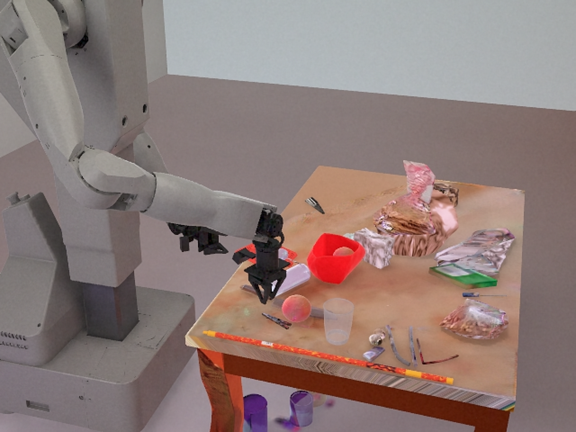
Comparing the clear cup at (332, 322) with the crumpled bag at (382, 252), the nearer to the camera is the clear cup.
The purple cylinder at (303, 418) lies at a distance from the crumpled bag at (382, 252) of about 0.6 meters.
Along the camera's viewing axis, the purple cylinder at (303, 418) is 2.2 meters out.
